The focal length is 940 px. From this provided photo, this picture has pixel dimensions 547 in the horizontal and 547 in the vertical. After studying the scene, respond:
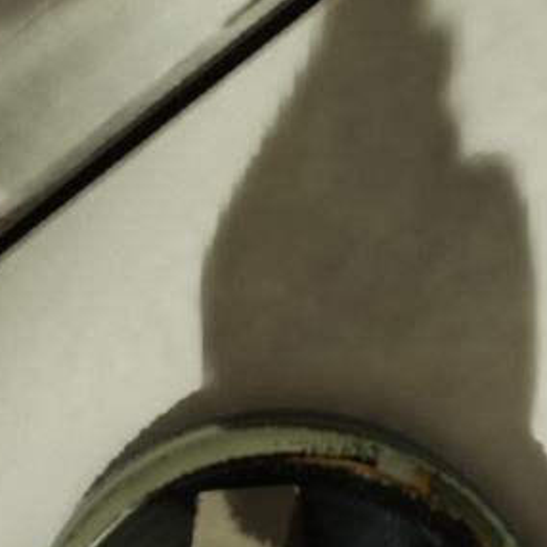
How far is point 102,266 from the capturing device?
11.0cm

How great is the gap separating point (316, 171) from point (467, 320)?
0.98 inches

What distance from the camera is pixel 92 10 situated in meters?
0.10

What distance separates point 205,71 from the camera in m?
0.12

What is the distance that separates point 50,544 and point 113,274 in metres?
0.03

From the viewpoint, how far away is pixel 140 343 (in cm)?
11.1

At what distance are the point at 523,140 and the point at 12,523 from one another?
75mm

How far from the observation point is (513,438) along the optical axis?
11.1 cm

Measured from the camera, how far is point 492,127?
0.358ft

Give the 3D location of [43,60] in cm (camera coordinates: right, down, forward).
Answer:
(-2.4, -2.3, 9.8)

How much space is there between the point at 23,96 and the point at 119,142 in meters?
0.02

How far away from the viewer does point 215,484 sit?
103mm

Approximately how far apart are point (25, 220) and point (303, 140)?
0.124 feet

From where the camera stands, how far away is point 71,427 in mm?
111

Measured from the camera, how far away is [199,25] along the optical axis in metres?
0.11

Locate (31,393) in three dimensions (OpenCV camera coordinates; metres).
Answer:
(-0.028, 0.014, 0.111)

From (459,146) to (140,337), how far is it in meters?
0.04

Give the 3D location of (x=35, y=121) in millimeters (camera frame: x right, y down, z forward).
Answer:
(-28, -18, 108)
